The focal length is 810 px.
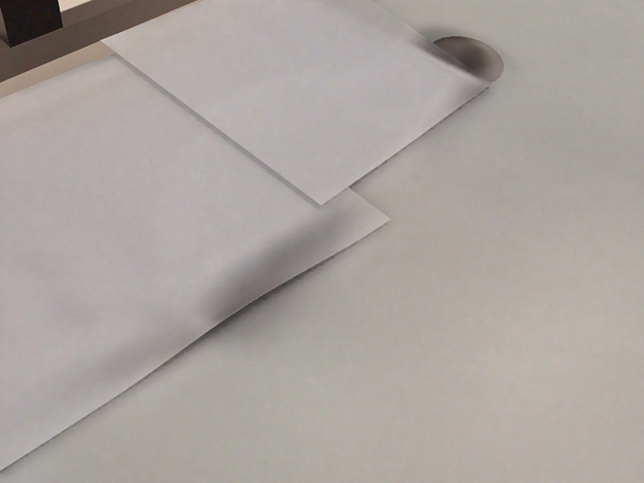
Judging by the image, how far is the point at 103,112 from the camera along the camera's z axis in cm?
52.6

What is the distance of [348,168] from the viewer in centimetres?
51.1

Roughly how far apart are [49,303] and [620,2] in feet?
1.69

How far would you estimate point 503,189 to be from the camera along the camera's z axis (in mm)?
517

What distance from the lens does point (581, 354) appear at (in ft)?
1.45

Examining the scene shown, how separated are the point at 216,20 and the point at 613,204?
0.31 m

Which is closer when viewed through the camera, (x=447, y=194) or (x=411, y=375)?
(x=411, y=375)

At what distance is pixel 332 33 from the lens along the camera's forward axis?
0.60 m

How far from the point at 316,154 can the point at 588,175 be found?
18.0 cm

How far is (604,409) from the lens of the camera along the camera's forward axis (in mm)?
420

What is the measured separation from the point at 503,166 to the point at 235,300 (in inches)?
8.24

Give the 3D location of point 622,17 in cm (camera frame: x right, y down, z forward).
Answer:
(24.5, -18.3, 65.6)

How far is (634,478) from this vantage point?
39.6 centimetres

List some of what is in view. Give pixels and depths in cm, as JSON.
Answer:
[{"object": "white paper sheets", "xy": [344, 119], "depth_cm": 54.2}]

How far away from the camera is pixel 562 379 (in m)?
0.43

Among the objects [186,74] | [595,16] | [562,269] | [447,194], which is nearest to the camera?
[562,269]

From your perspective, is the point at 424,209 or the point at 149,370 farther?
the point at 424,209

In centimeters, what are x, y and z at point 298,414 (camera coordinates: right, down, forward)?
(-1.2, 8.6, 40.2)
